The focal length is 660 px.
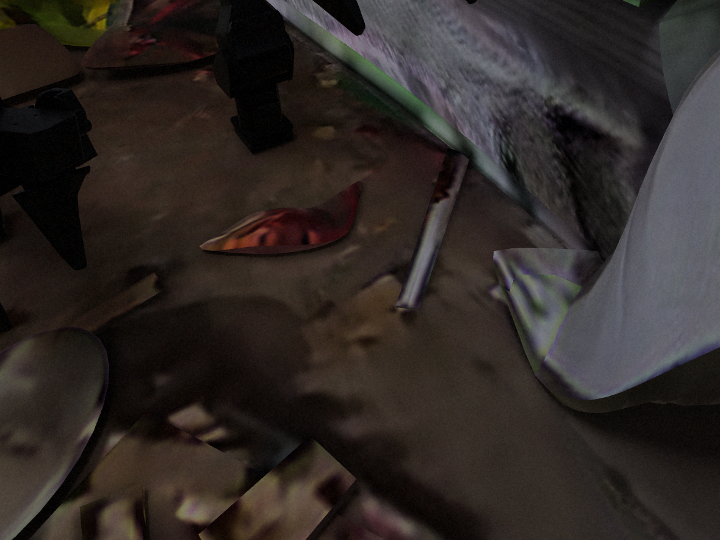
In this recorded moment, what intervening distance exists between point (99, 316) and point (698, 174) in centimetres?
52.8

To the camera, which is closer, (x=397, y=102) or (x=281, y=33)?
(x=281, y=33)

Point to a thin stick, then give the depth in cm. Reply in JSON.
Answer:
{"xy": [435, 235], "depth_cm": 70.6}

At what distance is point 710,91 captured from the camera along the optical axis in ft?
1.298

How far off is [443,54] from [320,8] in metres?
0.318

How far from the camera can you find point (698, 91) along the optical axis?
41.8cm

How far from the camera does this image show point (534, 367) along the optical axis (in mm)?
575

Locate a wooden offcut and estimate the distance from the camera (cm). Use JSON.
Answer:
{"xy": [280, 522], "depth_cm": 46.1}

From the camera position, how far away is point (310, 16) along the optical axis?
1.037 m

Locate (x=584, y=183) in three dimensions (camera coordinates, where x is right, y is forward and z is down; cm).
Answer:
(21.0, 62.0, -8.1)

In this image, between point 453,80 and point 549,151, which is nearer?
point 549,151

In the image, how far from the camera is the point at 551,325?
60.5 centimetres

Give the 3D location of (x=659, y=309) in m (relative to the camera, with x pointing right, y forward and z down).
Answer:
(0.199, 0.440, 0.026)

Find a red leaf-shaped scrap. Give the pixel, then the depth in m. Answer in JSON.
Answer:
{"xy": [332, 213], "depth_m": 0.717}

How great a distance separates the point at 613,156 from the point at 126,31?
0.824m

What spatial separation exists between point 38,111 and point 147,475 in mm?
281

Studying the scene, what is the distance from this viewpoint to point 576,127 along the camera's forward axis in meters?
0.610

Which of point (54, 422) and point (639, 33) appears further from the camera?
point (54, 422)

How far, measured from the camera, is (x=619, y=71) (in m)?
0.546

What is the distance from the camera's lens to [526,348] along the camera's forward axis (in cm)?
58.4
